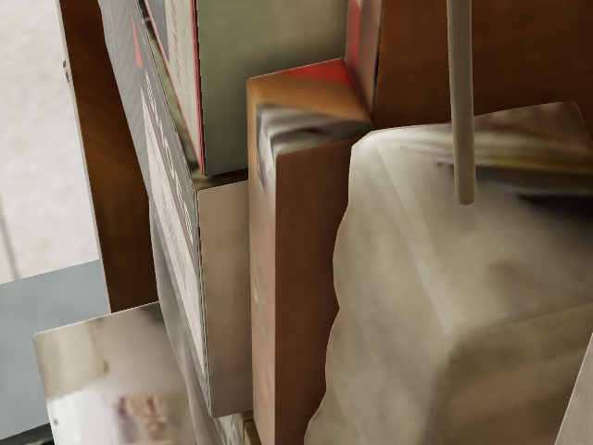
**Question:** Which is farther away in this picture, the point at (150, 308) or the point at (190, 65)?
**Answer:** The point at (150, 308).

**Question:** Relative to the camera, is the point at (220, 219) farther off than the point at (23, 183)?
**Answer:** No.

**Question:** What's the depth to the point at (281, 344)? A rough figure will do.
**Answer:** About 41 centimetres.

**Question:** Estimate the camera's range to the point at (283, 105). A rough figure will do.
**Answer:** About 35 centimetres.

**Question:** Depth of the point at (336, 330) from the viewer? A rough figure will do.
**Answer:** About 39 centimetres.

